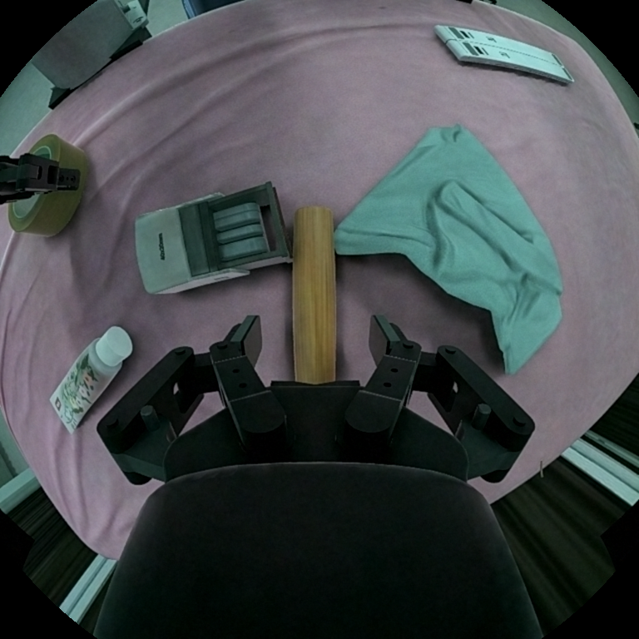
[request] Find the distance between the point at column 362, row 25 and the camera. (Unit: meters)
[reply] 0.17 meters
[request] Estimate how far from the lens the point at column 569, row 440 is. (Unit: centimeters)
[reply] 22 centimeters
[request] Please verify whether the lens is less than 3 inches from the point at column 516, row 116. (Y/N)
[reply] N
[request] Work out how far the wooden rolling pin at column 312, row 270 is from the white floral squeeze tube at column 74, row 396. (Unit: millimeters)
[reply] 260 millimeters
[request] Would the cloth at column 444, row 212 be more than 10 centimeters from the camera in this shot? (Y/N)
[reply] Y
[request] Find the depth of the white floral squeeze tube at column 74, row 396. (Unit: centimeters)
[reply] 18 centimeters
